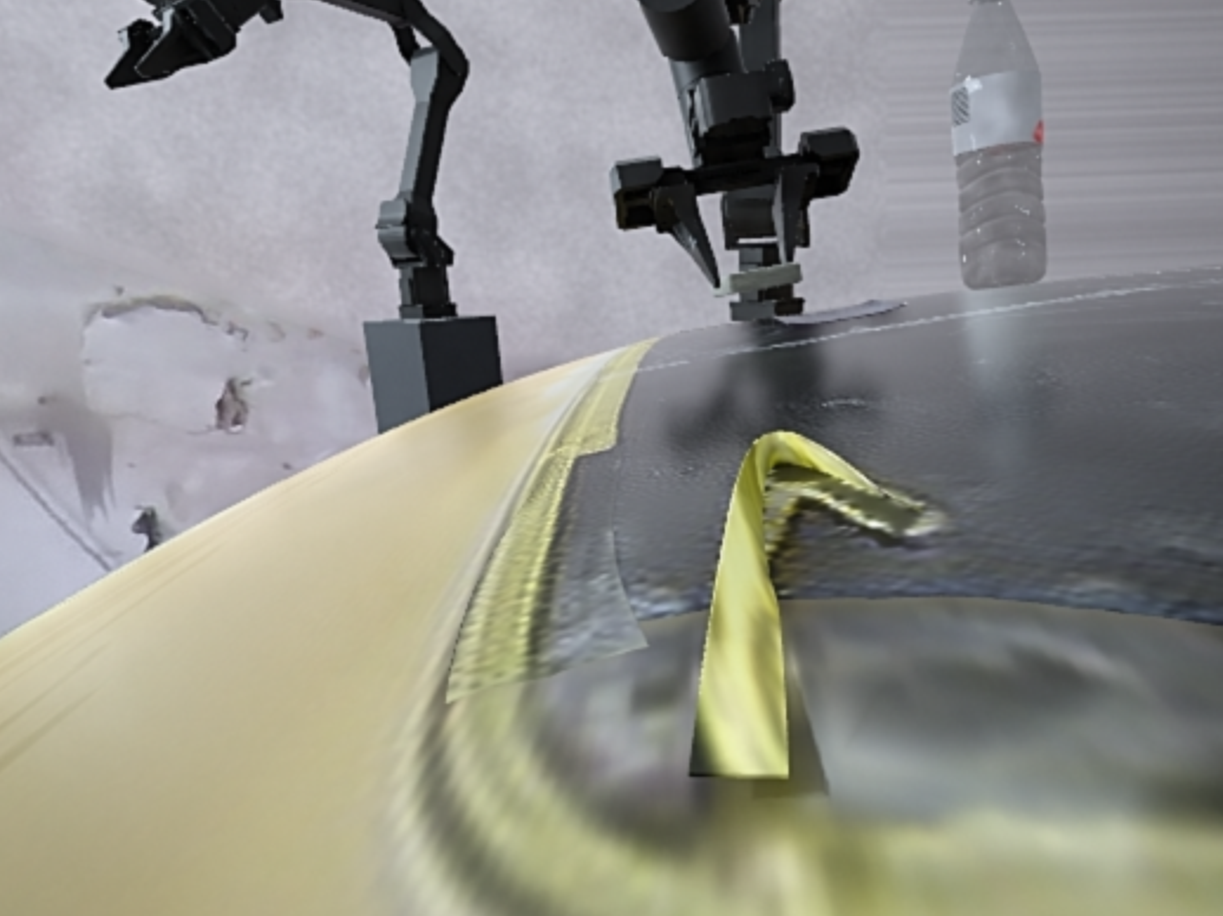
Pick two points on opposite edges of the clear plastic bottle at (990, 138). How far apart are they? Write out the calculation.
Physical size ≈ 6.3 cm
Edge pixels: (954, 141), (1043, 136)
Size in the image = √((1043 − 954)² + (141 − 136)²) = 89 px
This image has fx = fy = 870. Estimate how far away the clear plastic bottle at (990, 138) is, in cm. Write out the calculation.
Distance = focal length × physical size ÷ size in the image = 870 × 6.3 ÷ 89 = 61.6 cm
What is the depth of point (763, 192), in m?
0.897
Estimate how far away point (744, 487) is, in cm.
19.6
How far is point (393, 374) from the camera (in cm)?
130.7
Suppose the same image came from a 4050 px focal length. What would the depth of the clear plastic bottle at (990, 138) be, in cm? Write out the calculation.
Distance = focal length × physical size ÷ size in the image = 4050 × 6.3 ÷ 89 = 286.7 cm
